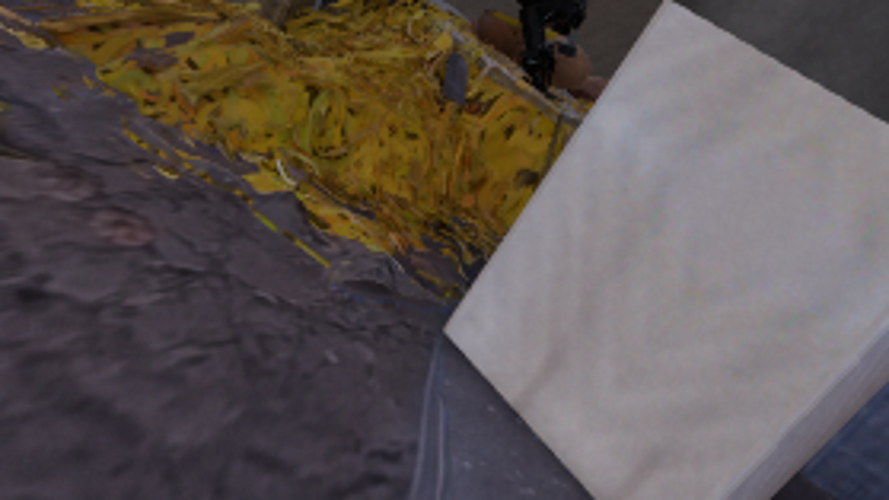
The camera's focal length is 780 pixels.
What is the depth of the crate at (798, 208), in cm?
99.8
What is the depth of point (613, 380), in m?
1.078
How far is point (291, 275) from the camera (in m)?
1.215
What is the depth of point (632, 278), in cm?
106.7
